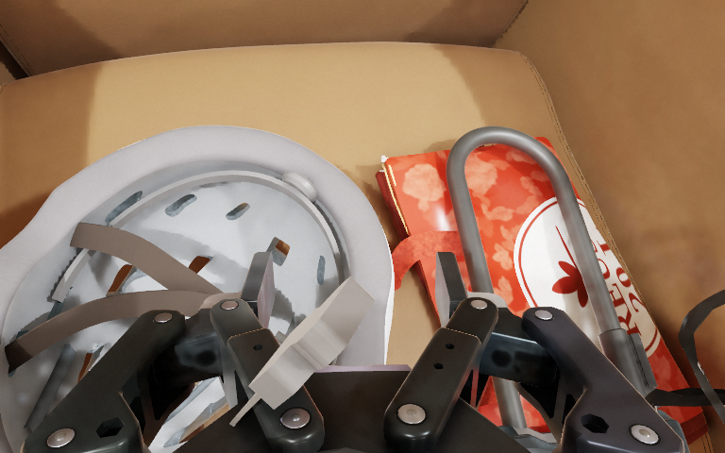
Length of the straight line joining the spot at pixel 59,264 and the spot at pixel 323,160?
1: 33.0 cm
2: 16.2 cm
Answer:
2
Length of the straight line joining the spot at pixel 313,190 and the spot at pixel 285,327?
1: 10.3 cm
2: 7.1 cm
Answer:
1
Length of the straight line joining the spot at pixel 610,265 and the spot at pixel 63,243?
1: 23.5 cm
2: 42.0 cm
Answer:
2
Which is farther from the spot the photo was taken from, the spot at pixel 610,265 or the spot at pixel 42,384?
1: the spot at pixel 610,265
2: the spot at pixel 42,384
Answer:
1
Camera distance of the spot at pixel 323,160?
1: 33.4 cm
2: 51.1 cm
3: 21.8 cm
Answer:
1
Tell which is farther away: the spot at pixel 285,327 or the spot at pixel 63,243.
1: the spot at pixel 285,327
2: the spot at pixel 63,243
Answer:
1
